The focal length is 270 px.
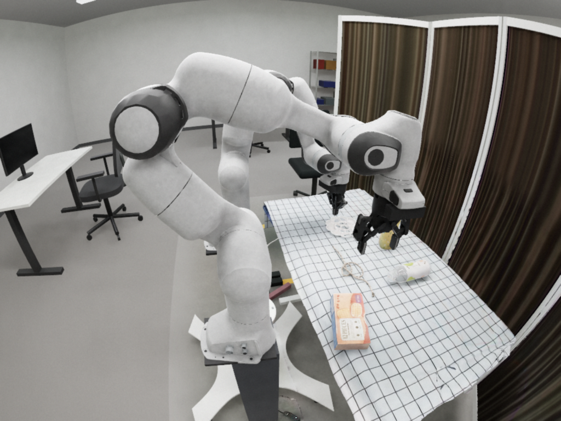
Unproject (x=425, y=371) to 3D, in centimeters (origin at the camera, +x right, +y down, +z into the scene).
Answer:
(41.2, 45.7, 61.1)

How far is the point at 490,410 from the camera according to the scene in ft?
2.509

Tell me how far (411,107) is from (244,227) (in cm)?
124.1

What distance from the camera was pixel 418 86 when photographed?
48.58 inches

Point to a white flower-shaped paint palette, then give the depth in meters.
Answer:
[332,224], 1.289 meters

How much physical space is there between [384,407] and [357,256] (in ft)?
2.060

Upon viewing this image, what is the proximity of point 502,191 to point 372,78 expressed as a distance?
919 millimetres

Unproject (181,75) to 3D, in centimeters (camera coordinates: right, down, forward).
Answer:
(-14.7, -20.0, 35.7)

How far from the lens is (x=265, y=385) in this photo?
2.658ft

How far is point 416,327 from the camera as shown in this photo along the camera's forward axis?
75.9 centimetres

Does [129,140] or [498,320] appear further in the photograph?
[498,320]

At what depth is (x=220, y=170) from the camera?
0.906 meters

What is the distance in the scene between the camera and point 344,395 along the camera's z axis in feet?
2.049

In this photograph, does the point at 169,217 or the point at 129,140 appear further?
the point at 169,217

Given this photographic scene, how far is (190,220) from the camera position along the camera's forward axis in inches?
18.29

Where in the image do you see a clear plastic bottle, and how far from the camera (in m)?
(408, 271), 0.909 m

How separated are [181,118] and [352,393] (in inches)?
29.94

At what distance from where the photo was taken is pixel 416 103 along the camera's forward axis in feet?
4.211

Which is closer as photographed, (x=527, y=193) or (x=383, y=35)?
(x=527, y=193)
